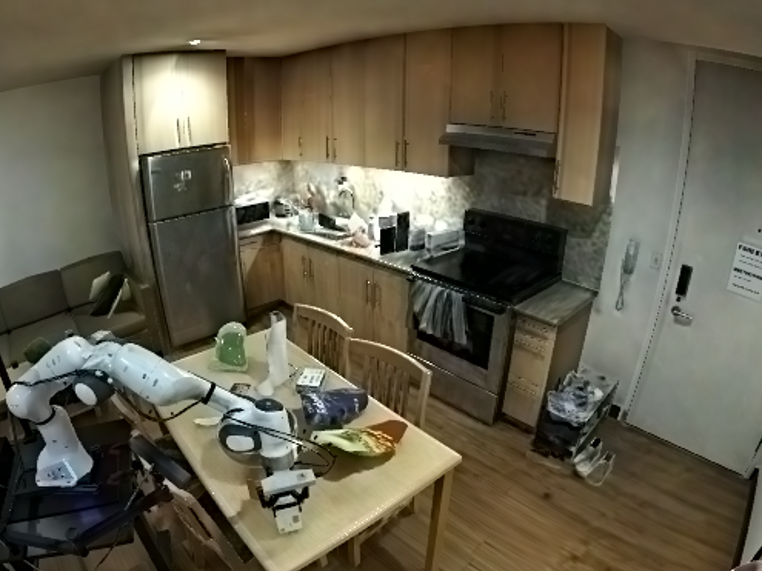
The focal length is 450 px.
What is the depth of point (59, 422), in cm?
110.3
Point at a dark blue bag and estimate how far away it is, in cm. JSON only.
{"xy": [344, 407], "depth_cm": 165.0}
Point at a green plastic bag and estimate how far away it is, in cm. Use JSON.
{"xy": [233, 343], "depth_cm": 196.3}
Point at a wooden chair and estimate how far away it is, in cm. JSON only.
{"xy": [331, 320], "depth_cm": 224.4}
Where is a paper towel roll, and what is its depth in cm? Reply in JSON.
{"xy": [282, 371], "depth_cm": 185.7}
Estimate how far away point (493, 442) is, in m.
2.683
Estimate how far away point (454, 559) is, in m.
1.920
